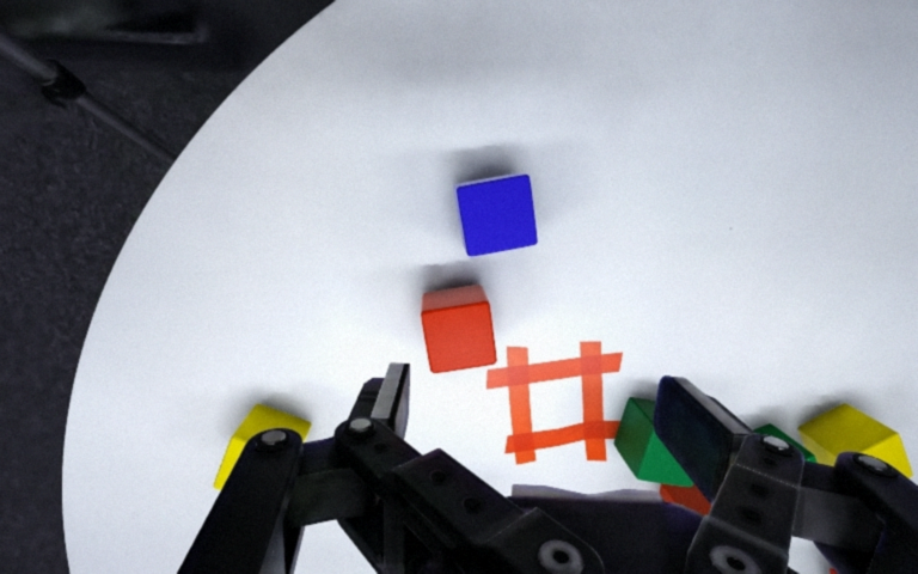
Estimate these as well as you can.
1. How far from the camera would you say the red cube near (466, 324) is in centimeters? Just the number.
32.4
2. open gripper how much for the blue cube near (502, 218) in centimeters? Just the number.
5.1
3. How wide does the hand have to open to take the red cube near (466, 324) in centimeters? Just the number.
4.9
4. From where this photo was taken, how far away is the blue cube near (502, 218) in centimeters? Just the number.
30.7
